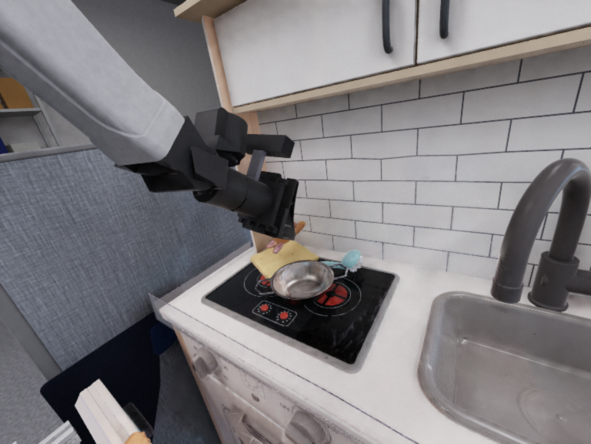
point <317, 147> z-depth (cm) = 44.1
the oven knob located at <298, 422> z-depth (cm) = 26.7
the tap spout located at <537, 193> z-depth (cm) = 20.7
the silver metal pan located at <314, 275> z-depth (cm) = 41.9
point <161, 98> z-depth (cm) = 21.9
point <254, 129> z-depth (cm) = 48.5
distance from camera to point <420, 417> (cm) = 21.9
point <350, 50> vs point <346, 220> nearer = point <350, 50>
